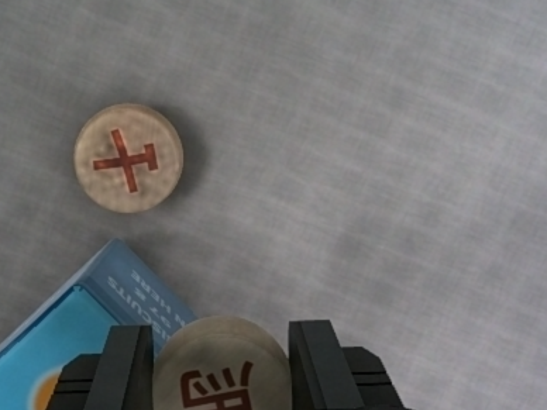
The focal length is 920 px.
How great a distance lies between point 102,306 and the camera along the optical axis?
0.581 feet

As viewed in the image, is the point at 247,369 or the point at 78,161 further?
the point at 78,161

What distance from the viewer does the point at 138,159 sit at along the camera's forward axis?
206 mm

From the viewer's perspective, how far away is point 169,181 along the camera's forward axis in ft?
0.68

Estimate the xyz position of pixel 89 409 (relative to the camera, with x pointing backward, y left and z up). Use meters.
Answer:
(-0.121, 0.025, -0.027)

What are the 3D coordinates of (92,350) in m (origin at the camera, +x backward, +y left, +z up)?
(-0.178, 0.035, -0.028)

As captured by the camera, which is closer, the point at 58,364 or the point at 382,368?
the point at 382,368

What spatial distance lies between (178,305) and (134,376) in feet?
0.29

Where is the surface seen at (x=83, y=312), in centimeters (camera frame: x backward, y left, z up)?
(-17.6, 3.7, -2.1)

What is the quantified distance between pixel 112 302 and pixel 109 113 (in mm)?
46

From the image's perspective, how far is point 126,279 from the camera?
0.20 metres

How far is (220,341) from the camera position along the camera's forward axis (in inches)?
5.96

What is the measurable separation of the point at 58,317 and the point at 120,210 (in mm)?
40

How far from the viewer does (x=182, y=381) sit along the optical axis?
0.500 ft

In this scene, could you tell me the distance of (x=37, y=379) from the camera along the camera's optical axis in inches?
7.02

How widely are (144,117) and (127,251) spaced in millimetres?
34

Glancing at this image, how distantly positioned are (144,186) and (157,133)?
1.3cm

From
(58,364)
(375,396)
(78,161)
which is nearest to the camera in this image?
(375,396)

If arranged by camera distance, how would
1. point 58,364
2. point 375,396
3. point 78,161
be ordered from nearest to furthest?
point 375,396, point 58,364, point 78,161

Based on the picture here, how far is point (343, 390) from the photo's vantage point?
127mm

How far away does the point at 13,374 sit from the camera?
0.583 ft

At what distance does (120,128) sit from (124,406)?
95 mm
